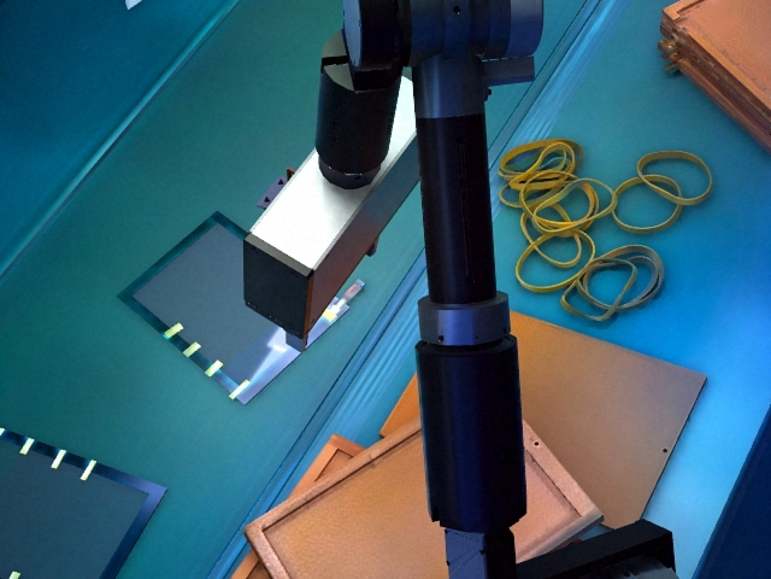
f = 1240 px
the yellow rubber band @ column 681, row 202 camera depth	1.2 metres
